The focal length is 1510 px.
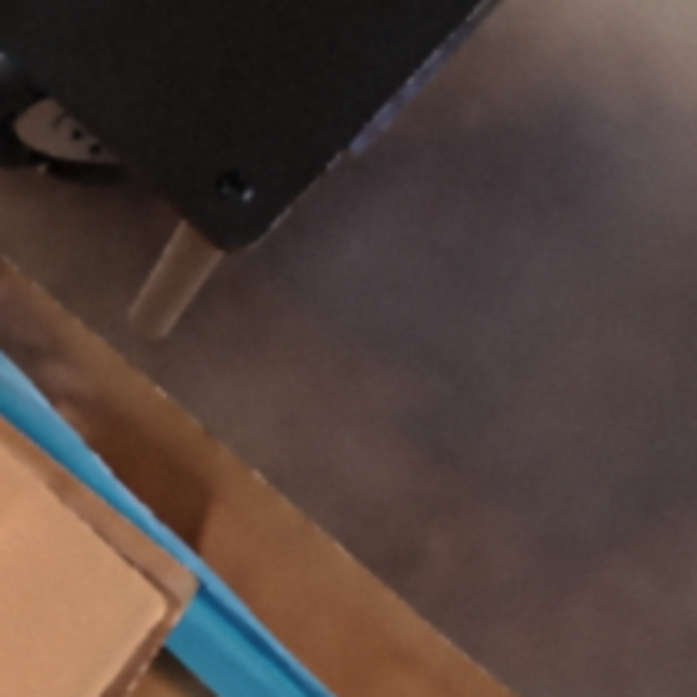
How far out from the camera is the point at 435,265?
92.5 cm

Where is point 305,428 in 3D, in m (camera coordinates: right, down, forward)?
(-0.025, 0.046, 0.877)

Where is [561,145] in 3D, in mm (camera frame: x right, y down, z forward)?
(134, -129, 971)

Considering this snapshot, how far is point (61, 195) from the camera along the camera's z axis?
34.15 inches

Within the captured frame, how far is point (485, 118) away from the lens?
3.148ft

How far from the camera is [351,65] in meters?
0.555

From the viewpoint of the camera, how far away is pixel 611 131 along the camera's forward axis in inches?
38.74

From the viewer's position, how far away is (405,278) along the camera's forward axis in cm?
91.7

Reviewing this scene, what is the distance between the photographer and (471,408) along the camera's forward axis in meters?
0.910

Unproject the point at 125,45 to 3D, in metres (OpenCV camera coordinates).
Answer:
(-0.079, -0.108, 0.531)

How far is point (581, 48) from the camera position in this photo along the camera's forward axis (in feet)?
3.259

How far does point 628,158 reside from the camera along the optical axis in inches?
38.68

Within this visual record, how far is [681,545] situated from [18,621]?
0.655 m
